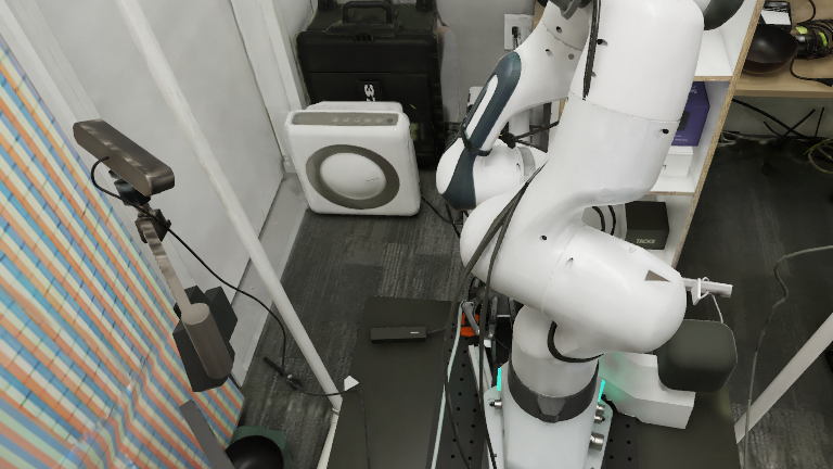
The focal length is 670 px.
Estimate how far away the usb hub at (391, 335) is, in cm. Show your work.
Actual size ≈ 9.3 cm
Edge pixels: (371, 336), (426, 334)
Size in the image = √((426 - 371)² + (336 - 334)²) = 55 px
Depth = focal length × actual size / size in the image = 670 × 9.3 / 55 = 113.3 cm
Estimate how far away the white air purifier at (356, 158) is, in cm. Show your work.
Actual size ≈ 42.7 cm
Edge pixels: (292, 158), (416, 158)
Size in the image = 416 - 292 = 124 px
Depth = focal length × actual size / size in the image = 670 × 42.7 / 124 = 230.7 cm
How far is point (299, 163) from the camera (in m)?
2.332
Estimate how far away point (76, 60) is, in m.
1.480
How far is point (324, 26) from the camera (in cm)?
238.2
